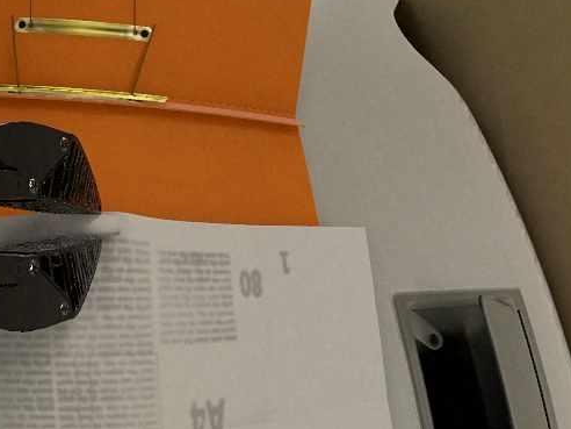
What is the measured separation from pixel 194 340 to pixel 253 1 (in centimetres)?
24.9

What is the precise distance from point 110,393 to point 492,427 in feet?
1.033

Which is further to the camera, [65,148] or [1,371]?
[1,371]

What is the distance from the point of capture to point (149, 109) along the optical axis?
11.69 inches

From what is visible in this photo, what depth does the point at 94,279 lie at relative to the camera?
18.7 centimetres

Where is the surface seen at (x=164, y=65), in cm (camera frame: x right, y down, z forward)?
(-8.7, -10.9, 30.3)

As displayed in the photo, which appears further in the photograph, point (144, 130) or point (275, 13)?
point (275, 13)

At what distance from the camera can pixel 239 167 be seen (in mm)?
297

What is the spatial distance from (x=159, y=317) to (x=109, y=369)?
0.034m

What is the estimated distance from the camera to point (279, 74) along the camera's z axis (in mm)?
334

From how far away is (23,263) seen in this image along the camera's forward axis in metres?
0.114

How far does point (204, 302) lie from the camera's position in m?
0.211

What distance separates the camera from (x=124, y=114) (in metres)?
0.287

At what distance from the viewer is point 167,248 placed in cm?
20.9

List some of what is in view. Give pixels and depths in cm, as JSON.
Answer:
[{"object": "yellow metal fastener strip", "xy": [127, 97], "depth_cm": 27.9}]

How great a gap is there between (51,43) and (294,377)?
0.272 meters

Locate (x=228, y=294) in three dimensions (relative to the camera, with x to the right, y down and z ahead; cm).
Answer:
(-2.9, 4.0, 21.9)
